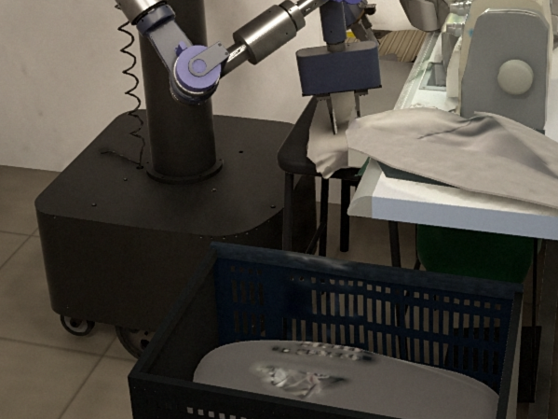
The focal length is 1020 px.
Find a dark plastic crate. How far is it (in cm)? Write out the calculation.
Location: (157, 394)
Edge pixels: (153, 335), (520, 335)
Size in the image = 520 − 153 = 367 px
Actual size ≈ 57.7 cm
Depth = focal length × actual size ÷ size in the image = 1020 × 57.7 ÷ 367 = 160.4 cm
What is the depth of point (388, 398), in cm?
165.5
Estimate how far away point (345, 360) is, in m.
1.75
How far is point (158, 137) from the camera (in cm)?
240.6
